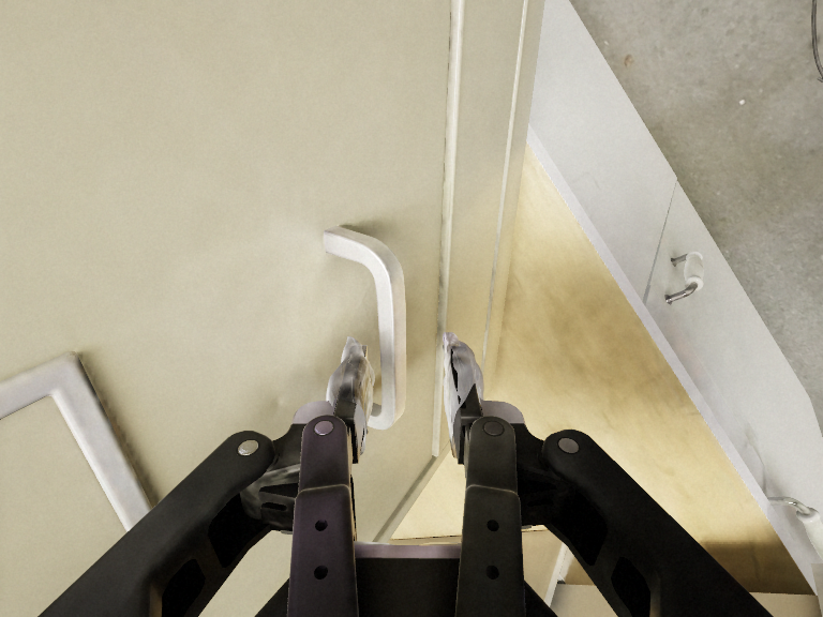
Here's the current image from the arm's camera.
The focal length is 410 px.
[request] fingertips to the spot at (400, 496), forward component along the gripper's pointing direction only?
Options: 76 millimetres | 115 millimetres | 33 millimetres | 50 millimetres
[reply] 50 millimetres
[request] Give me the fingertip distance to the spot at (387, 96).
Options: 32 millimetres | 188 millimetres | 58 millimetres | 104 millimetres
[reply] 104 millimetres
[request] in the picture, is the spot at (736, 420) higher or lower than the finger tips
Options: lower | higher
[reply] lower
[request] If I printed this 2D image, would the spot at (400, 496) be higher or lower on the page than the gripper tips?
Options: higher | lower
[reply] lower
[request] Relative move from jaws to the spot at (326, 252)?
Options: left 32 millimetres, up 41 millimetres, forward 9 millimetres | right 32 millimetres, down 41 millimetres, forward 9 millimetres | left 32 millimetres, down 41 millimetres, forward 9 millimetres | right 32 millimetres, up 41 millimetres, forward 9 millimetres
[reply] left 32 millimetres, up 41 millimetres, forward 9 millimetres
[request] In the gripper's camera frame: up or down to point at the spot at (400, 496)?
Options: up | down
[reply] down
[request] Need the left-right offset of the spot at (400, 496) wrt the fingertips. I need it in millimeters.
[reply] left 7 millimetres
